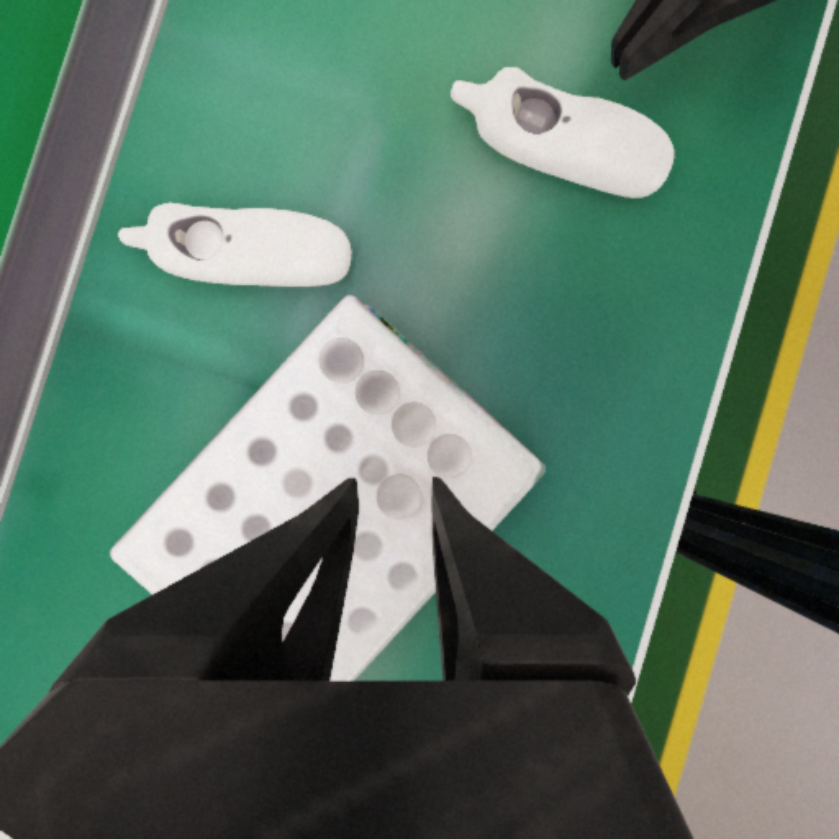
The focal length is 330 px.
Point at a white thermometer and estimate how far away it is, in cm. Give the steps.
Pixel: (579, 145)
Endpoints: (450, 91), (670, 170)
Span in pixels = sqrt((670 - 450)^2 + (170 - 91)^2) = 234 px
Physical span ≈ 11.7 cm
Distance = focal length * physical span / span in pixels = 330 * 11.7 / 234 = 16.5 cm
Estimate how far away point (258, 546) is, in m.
0.067
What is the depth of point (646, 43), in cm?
11.5
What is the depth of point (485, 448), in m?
0.148
